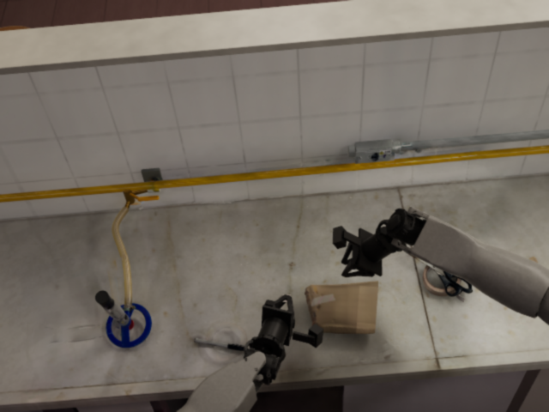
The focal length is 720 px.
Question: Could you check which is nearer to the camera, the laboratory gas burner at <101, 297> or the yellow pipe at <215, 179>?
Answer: the laboratory gas burner

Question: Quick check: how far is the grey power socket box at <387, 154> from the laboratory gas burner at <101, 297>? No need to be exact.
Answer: 0.8 metres

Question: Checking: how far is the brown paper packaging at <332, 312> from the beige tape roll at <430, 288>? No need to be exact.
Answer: 0.3 metres

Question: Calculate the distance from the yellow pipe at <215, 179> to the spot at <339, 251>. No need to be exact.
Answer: 0.4 metres

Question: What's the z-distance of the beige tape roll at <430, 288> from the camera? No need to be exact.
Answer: 1.8 metres

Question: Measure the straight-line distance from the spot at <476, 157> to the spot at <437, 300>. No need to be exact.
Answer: 0.4 metres

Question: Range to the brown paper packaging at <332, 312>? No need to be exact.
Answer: 1.7 metres

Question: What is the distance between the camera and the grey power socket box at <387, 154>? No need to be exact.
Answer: 1.9 metres

